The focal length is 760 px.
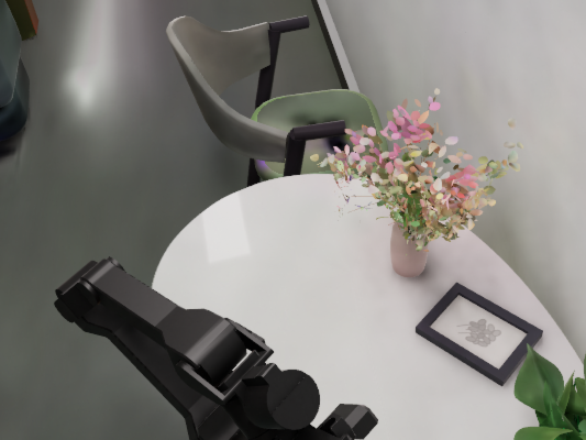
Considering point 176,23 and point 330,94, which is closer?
point 176,23

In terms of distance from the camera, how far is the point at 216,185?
8.578 ft

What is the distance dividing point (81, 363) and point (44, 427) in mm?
207

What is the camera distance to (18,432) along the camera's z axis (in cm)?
200.5

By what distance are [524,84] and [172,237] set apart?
1.494 meters

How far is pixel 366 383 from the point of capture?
1.157 metres

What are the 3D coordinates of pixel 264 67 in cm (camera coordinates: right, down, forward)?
(-8.1, -42.8, 214.8)

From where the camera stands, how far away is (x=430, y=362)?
1172 mm

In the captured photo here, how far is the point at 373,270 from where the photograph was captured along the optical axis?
1306 millimetres

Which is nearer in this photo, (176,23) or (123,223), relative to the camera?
(176,23)

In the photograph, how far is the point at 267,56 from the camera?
213.9 centimetres

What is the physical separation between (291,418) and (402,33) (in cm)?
138.6

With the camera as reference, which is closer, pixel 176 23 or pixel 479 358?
pixel 479 358

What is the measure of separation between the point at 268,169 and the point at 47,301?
849mm

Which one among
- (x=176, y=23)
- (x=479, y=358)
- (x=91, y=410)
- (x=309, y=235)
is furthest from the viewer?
(x=91, y=410)

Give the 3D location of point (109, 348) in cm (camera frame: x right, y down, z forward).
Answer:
(-52.6, 36.7, 217.3)

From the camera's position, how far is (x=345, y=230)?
1373 millimetres

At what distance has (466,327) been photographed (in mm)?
1200

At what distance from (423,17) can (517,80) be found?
0.524 meters

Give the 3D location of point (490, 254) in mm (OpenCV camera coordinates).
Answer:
(336, 59, 1307)

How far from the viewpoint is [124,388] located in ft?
6.804

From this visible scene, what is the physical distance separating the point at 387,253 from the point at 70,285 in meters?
0.580

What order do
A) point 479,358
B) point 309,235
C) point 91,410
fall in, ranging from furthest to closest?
point 91,410, point 309,235, point 479,358
